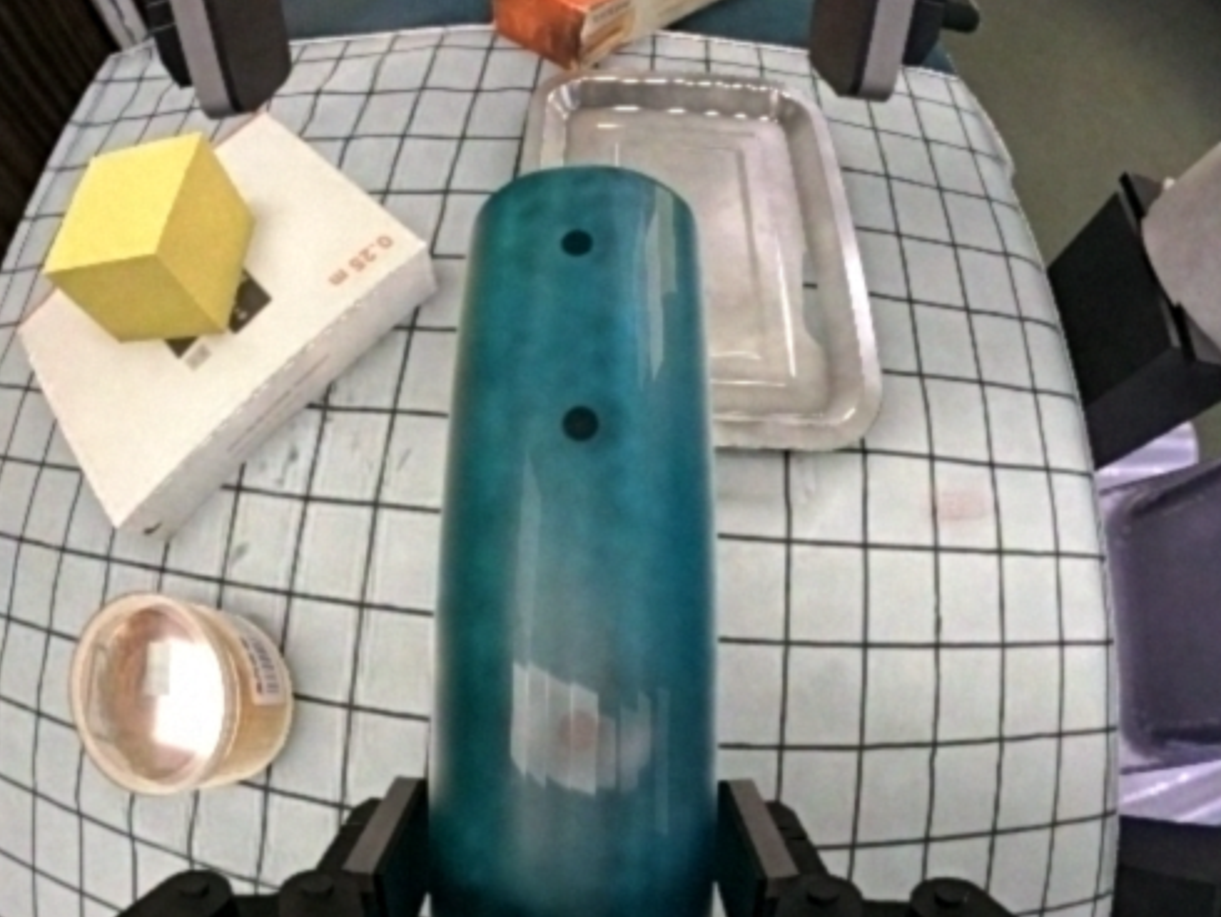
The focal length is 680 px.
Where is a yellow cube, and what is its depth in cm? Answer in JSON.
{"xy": [128, 235], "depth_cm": 22.6}
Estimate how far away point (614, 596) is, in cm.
10.2
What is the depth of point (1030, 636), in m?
0.28
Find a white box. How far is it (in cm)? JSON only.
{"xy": [153, 444], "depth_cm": 27.1}
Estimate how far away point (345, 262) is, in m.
0.30
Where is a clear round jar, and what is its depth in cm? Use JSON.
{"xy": [250, 751], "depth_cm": 23.4}
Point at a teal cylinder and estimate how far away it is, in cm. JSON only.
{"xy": [599, 639], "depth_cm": 10.0}
